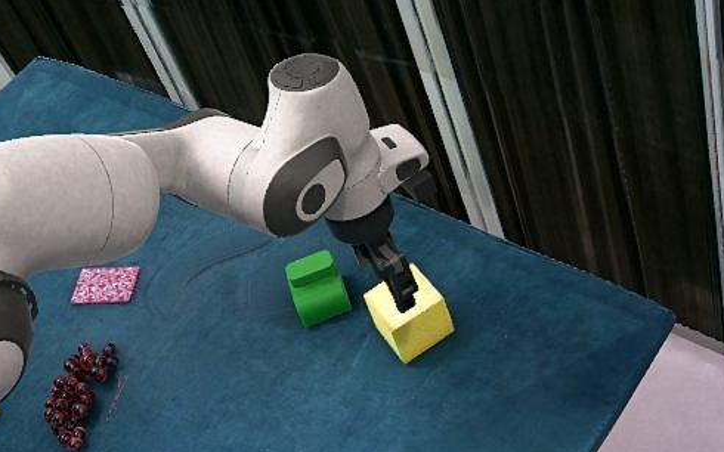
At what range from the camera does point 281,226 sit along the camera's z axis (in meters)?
1.247

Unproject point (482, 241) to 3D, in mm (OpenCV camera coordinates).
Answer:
(153, 20, 1648)

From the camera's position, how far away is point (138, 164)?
1.075 m

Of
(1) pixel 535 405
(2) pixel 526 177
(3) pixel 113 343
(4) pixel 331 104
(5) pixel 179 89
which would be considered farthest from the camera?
(5) pixel 179 89

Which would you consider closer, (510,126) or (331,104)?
(331,104)

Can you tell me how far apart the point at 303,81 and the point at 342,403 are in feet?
1.519

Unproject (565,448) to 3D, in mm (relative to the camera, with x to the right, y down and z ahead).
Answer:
(225, 247, 1430)

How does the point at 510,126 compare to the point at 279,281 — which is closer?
the point at 279,281

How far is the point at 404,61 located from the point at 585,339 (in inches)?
30.12

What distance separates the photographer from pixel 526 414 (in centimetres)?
147.1

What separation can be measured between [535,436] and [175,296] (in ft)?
1.778

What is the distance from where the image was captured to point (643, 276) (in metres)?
2.199

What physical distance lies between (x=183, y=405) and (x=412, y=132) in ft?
2.756

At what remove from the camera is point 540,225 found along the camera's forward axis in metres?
2.289

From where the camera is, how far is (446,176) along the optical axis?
234.9cm

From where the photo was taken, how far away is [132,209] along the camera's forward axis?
1.059 metres

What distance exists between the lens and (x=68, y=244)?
1.021m
